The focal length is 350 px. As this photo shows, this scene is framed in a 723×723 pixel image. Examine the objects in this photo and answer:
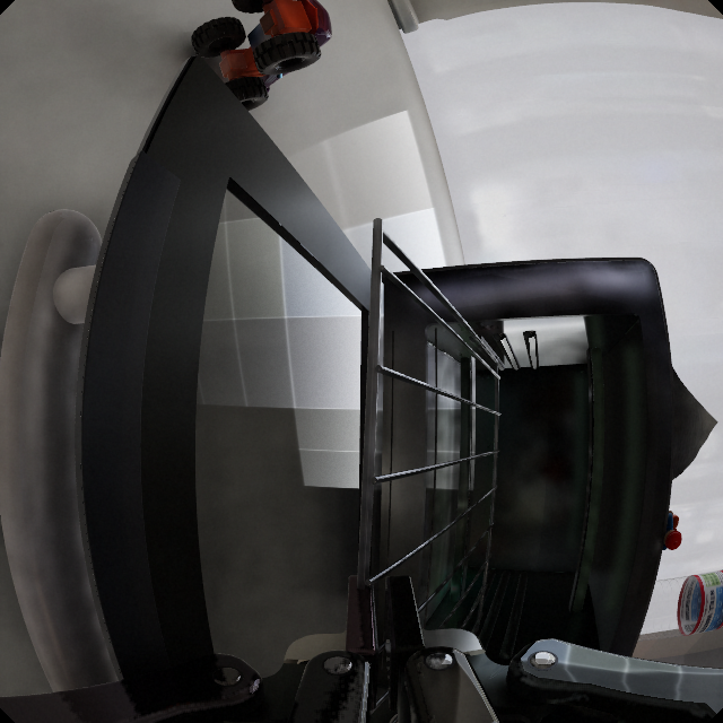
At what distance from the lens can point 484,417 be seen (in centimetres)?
37.5

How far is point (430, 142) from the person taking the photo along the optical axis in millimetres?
483

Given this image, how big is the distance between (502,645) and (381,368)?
0.262 m

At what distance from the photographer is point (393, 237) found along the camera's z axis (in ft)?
1.004

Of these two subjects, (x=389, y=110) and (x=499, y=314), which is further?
(x=389, y=110)

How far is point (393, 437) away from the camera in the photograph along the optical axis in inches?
7.72

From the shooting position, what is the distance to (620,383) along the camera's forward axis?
0.720 feet

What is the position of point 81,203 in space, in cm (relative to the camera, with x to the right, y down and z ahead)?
(-9.5, -5.4, 8.2)

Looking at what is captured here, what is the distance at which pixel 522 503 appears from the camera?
33.5cm

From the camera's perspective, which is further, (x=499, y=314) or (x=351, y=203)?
(x=351, y=203)

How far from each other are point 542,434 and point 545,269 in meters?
0.228

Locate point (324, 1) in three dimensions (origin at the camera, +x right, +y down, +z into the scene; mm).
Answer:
(-39, -380, 221)

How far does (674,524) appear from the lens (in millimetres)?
131

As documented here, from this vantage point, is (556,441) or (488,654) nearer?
(488,654)

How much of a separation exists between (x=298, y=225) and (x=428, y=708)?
127 millimetres

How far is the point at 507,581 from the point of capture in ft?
0.971

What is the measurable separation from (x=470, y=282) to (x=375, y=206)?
133mm
